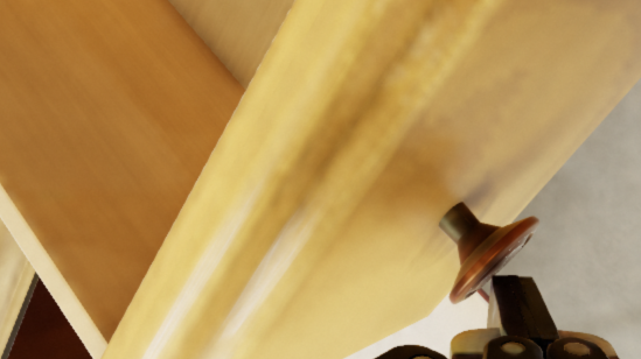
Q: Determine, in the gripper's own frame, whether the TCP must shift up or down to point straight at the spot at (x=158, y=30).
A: Shift up.
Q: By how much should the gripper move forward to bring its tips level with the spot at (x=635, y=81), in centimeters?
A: 5.6 cm ahead.
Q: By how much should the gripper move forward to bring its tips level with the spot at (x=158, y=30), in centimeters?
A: 14.5 cm ahead.
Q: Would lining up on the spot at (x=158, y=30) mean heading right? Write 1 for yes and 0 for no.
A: 0
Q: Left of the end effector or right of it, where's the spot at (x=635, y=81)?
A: Right for the spot at (x=635, y=81).
